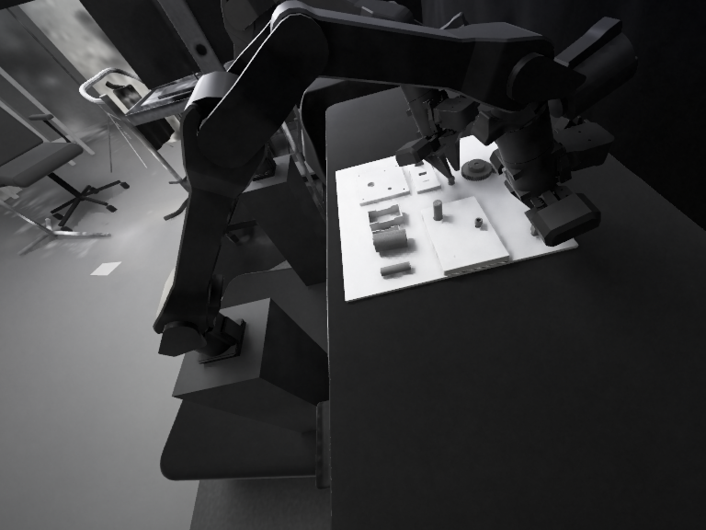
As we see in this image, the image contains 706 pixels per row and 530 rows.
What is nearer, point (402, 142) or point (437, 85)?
point (437, 85)

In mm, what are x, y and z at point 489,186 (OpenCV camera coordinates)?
(281, -158, 519)

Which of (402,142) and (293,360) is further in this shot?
(402,142)

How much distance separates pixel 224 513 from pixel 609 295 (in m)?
1.342

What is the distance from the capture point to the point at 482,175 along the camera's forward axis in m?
0.530

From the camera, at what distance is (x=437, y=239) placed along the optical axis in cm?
45.9

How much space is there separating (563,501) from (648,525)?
6.8cm

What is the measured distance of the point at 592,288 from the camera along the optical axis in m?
0.349

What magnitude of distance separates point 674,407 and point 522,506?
0.650 feet

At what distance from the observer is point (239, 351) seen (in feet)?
1.524

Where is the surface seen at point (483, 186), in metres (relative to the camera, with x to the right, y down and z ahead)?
(0.270, -0.159, 0.524)

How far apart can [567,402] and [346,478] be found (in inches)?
10.62

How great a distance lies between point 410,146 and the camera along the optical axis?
459mm

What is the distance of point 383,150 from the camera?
71.3cm

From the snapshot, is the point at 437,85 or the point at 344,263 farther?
the point at 344,263

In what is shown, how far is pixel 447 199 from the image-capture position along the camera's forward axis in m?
0.531

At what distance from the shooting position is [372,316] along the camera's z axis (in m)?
0.430
